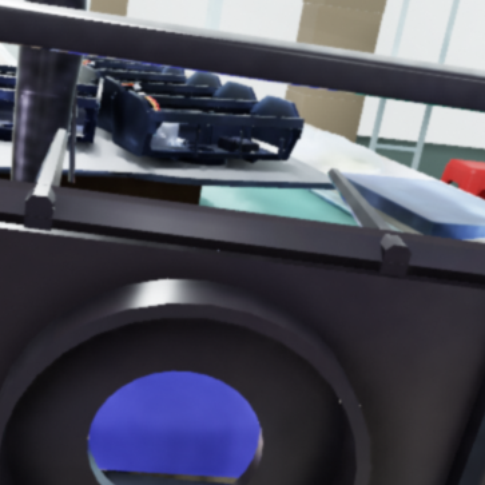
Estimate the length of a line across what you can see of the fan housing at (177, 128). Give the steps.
Actual span ~ 20.6 cm
Opposite edges: (111, 126), (301, 132)
Span in the image = sqrt((301 - 111)**2 + (132 - 126)**2) = 190 px
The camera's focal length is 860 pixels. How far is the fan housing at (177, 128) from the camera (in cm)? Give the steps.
Distance from the camera = focal length * actual span / span in the image = 860 * 20.6 / 190 = 93.2 cm
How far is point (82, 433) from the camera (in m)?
0.14
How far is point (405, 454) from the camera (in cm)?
14.3
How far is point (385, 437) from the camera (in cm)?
14.2
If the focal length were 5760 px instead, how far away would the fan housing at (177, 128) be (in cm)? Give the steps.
Distance from the camera = focal length * actual span / span in the image = 5760 * 20.6 / 190 = 624.5 cm
